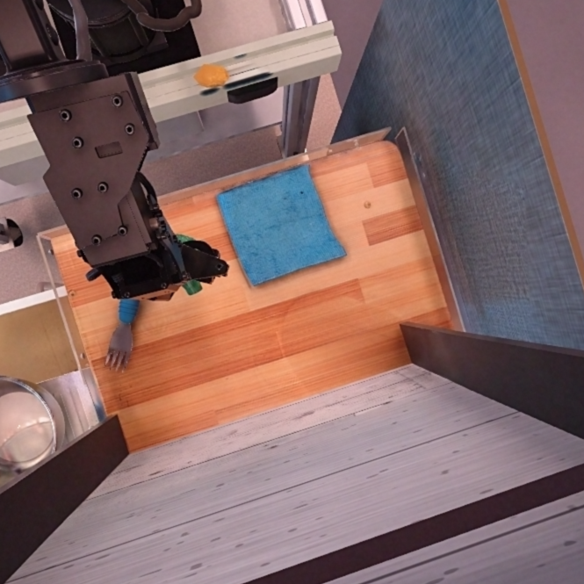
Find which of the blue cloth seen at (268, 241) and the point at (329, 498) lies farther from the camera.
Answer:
blue cloth seen at (268, 241)
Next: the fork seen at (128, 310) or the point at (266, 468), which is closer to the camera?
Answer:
point at (266, 468)
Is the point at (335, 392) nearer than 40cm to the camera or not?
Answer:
Nope
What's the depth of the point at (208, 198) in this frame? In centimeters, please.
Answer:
51
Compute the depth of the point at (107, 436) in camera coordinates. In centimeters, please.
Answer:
46
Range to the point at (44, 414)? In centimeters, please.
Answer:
47
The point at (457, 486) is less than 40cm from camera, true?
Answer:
Yep
